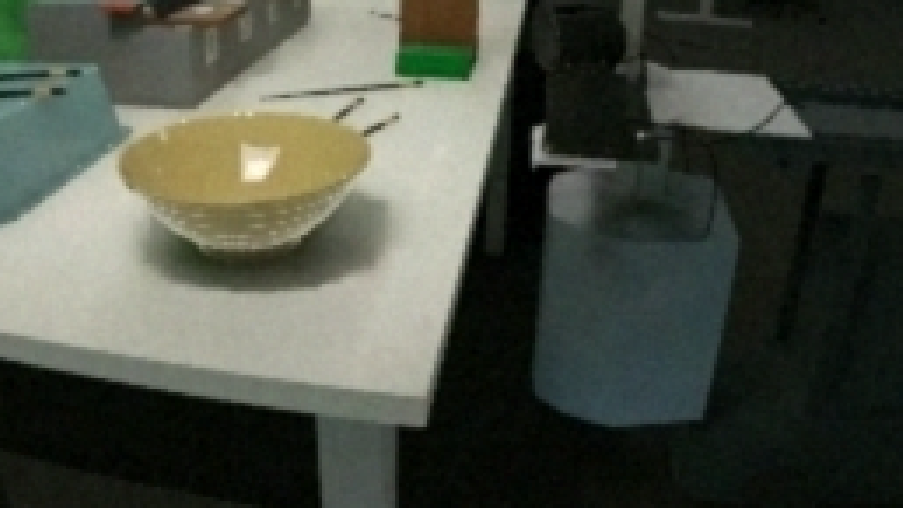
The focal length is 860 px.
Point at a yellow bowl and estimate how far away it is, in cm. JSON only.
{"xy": [271, 183], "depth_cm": 81.2}
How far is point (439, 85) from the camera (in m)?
1.23
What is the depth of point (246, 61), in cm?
129.4
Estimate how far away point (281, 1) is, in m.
1.44
